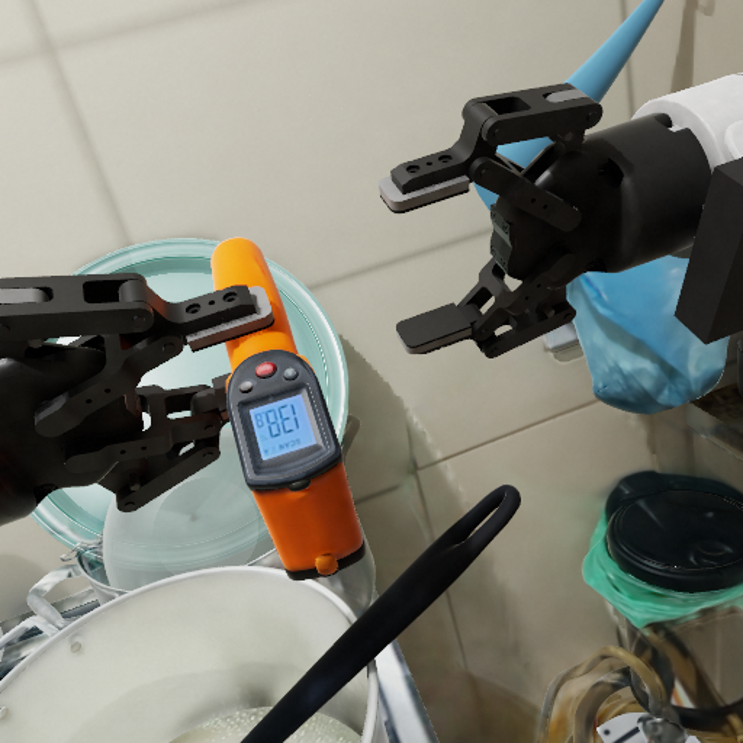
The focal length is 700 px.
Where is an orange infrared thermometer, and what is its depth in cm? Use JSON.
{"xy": [260, 409], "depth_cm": 27.9}
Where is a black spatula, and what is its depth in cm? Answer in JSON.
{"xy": [357, 656], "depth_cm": 41.7}
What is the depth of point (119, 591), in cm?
57.2
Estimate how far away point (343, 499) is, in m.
0.28
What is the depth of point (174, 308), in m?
0.29
